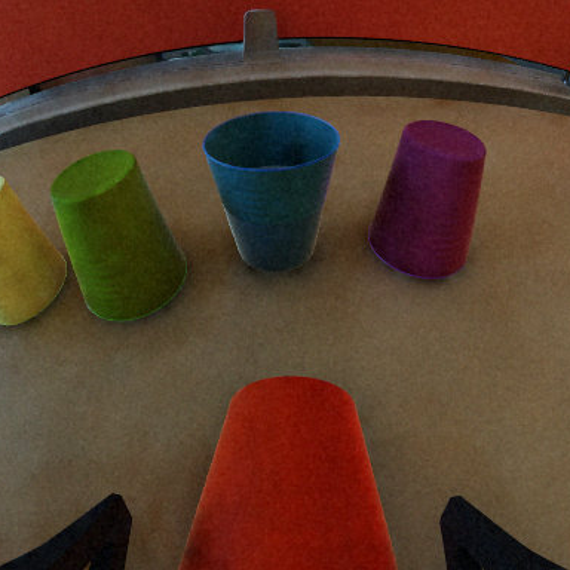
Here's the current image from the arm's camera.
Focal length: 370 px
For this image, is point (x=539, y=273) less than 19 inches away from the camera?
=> yep
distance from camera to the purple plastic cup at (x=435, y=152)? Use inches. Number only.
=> 6.9
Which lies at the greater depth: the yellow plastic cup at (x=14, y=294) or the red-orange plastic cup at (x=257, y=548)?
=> yellow plastic cup
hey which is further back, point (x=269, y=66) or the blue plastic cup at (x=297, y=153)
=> point (x=269, y=66)
